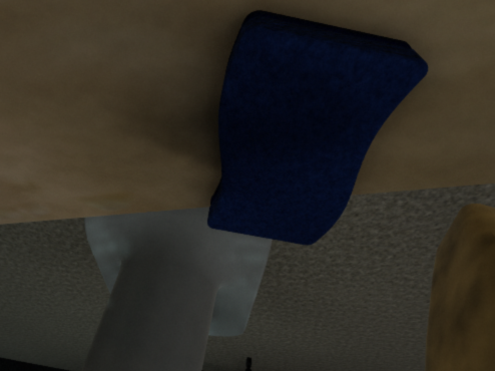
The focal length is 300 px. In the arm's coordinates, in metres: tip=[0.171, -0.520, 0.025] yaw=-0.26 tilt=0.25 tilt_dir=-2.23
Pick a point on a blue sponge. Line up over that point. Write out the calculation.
Blue sponge: pixel (286, 119)
Where the gripper would land: (225, 114)
Error right in the picture ≈ 0.024 m
Error up in the picture ≈ -0.001 m
Picture right, in the arm's axes = (cos(yaw), sin(yaw)) = (cos(-0.26), sin(-0.26)) = (0.966, -0.257)
Picture up, in the arm's axes = (-sin(yaw), cos(yaw)) = (0.257, 0.966)
Move = error right × picture right + error up × picture up = 0.024 × (0.966, -0.257) + (-0.001) × (0.257, 0.966) = (0.023, -0.007) m
Goal = tip + move = (0.171, -0.520) + (0.023, -0.007) = (0.194, -0.527) m
Length of the move = √(0.023² + (-0.007)²) = 0.024 m
Lined up before the move (within 0.02 m)? 0.024 ≥ 0.02, so no
